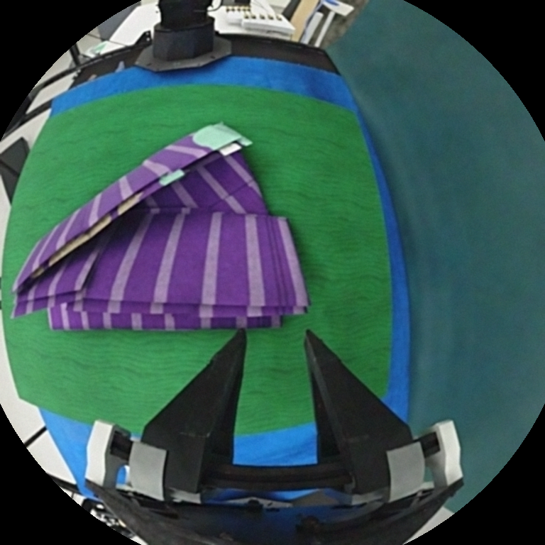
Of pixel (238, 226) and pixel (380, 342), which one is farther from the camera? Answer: pixel (380, 342)
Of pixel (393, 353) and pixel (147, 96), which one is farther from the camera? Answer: pixel (393, 353)
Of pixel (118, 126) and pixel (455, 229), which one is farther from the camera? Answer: pixel (455, 229)
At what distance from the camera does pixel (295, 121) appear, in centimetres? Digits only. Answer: 19.7
